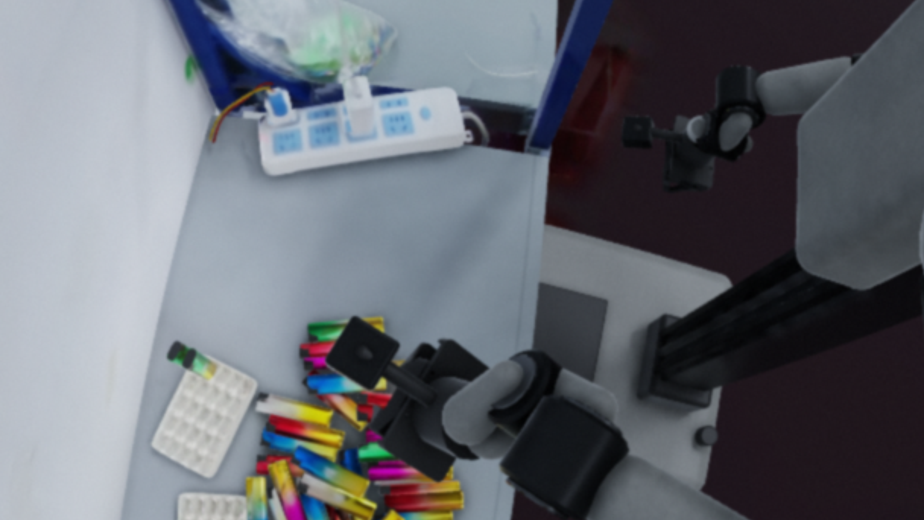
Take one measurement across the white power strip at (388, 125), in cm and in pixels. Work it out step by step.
Real size ~ 23.2 cm
Edge pixels: (260, 145), (461, 114)
Size in the image = sqrt((461 - 260)**2 + (145 - 114)**2) = 203 px
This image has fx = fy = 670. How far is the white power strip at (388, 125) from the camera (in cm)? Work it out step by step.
Depth = focal length * real size / size in the image = 670 * 23.2 / 203 = 76.6 cm
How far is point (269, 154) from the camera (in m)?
0.73
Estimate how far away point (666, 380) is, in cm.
115.6
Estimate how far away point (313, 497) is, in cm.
64.8
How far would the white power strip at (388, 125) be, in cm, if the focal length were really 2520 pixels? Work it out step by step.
Depth = focal length * real size / size in the image = 2520 * 23.2 / 203 = 288.0 cm
